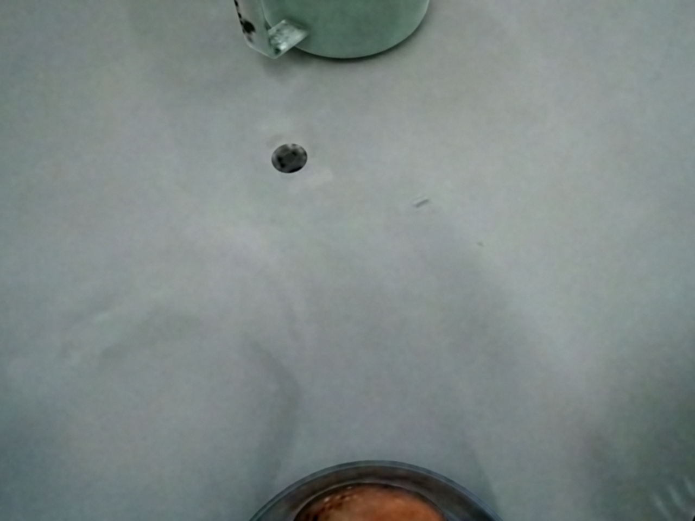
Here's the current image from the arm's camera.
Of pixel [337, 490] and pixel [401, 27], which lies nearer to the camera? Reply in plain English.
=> Depth-wise, of pixel [337, 490] and pixel [401, 27], the nearer is pixel [337, 490].
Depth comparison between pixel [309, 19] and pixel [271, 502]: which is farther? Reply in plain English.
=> Out of pixel [309, 19] and pixel [271, 502], the one further from the camera is pixel [309, 19].
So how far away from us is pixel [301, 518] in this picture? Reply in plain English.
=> Pixel [301, 518] appears at a camera distance of 16.2 centimetres.
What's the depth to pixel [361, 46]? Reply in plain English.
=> From the lens, pixel [361, 46] is about 29.0 centimetres away.
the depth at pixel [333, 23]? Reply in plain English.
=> Pixel [333, 23] appears at a camera distance of 27.0 centimetres.
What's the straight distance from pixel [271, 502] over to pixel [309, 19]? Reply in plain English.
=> Pixel [271, 502] and pixel [309, 19] are 24.6 centimetres apart.
